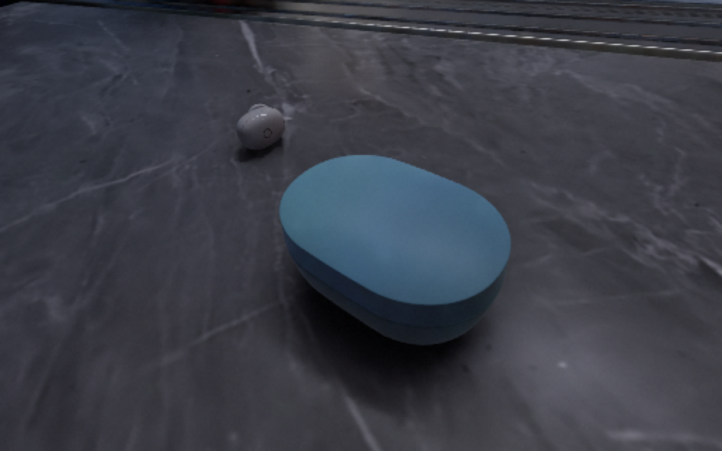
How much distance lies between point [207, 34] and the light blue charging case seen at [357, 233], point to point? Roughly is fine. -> 27 centimeters
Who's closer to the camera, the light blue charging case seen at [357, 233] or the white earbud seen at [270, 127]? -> The light blue charging case
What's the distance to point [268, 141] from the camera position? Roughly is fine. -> 15 centimeters
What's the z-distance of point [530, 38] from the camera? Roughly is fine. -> 23 centimeters
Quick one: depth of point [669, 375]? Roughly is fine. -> 8 centimeters
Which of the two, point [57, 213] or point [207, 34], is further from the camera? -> Point [207, 34]
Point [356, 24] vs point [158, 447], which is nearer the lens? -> Point [158, 447]
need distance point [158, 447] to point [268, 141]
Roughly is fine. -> 11 centimeters
